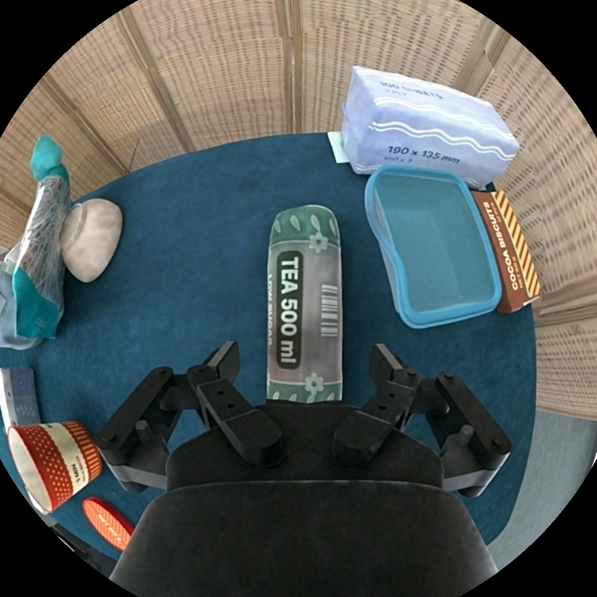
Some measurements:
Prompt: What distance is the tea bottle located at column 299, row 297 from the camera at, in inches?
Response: Approx. 6.4 inches

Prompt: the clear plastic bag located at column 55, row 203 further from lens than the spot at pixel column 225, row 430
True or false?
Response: True

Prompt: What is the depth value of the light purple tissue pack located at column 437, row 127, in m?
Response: Approx. 0.150 metres

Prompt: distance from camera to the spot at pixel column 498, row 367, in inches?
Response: Approx. 7.8 inches

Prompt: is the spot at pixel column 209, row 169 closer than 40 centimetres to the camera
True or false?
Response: True

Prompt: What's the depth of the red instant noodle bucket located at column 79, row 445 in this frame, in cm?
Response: Approx. 15.7 centimetres

